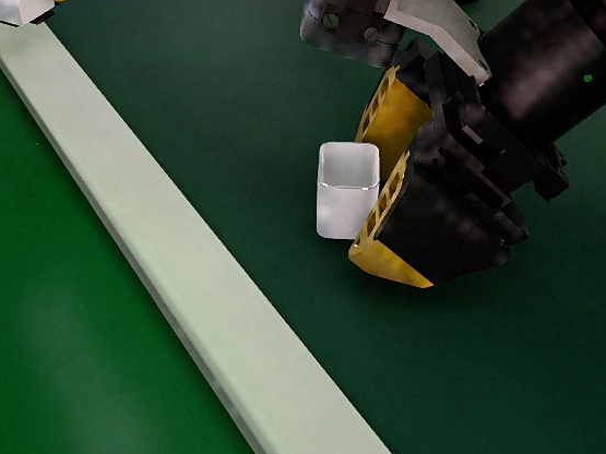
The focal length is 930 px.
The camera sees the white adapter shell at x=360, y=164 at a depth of 472 millimeters.
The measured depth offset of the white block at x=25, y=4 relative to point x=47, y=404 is 189 millimeters.
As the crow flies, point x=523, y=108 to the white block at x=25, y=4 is 331 millimeters.
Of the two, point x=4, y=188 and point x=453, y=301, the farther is point x=4, y=188.
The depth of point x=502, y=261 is 400 millimeters.
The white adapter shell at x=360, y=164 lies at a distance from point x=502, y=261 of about 102 millimeters.
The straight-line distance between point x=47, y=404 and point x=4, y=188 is 162 millimeters.
